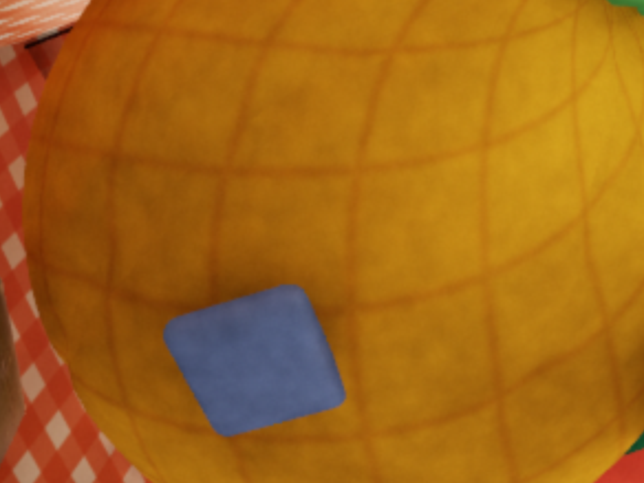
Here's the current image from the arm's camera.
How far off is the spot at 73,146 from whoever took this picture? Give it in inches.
4.4 inches
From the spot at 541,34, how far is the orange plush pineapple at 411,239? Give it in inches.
1.1 inches
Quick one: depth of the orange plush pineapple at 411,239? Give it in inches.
3.8 inches
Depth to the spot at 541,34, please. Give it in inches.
4.0 inches
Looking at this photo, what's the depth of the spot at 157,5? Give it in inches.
4.3 inches
